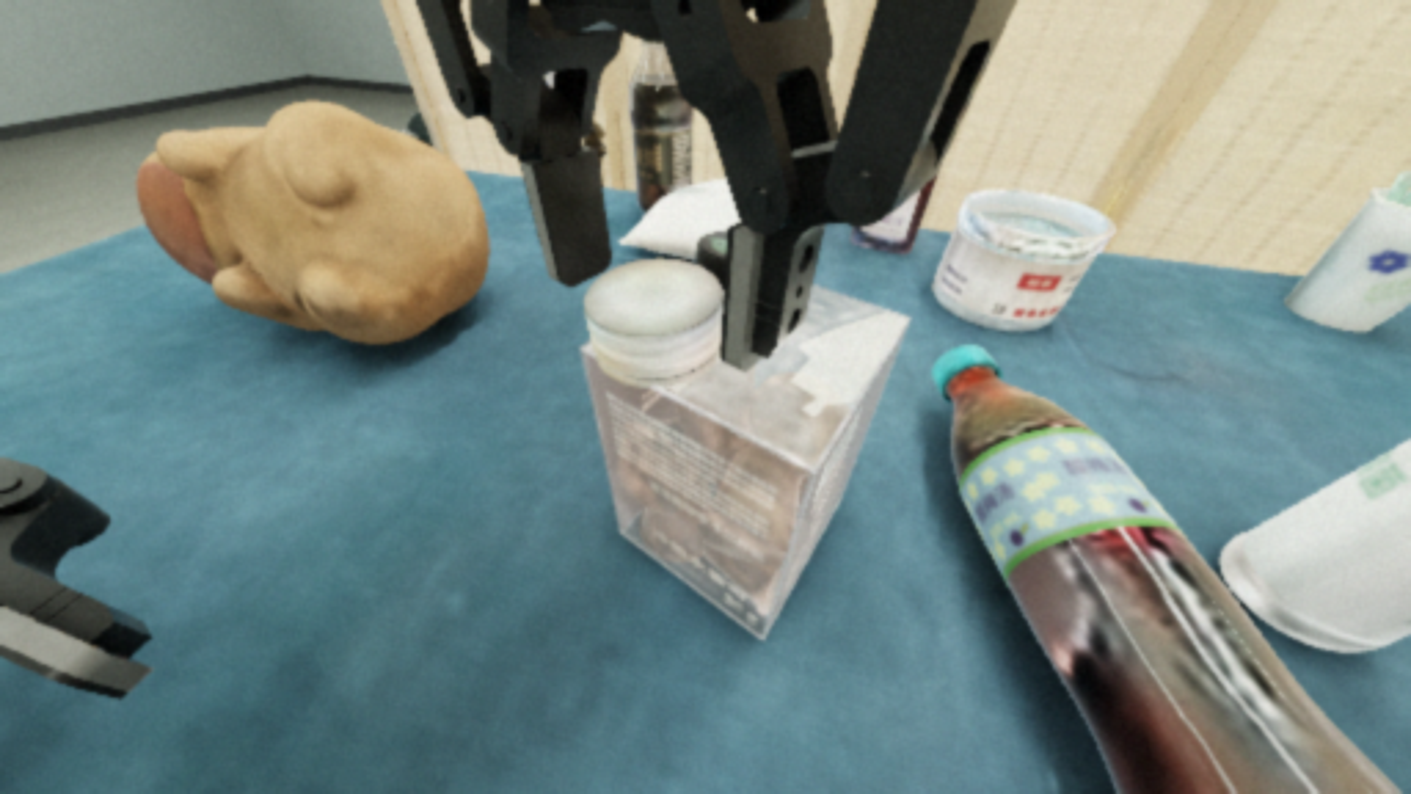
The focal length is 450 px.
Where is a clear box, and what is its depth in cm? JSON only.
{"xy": [781, 459], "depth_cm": 11.2}
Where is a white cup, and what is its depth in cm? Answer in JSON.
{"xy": [1329, 296], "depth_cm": 35.6}
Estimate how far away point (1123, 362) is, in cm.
32.4
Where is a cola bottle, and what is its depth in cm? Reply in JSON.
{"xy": [1070, 577], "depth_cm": 15.6}
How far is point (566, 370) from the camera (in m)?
0.305
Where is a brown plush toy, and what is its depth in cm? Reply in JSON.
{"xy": [227, 216], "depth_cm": 26.4}
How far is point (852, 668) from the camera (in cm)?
17.7
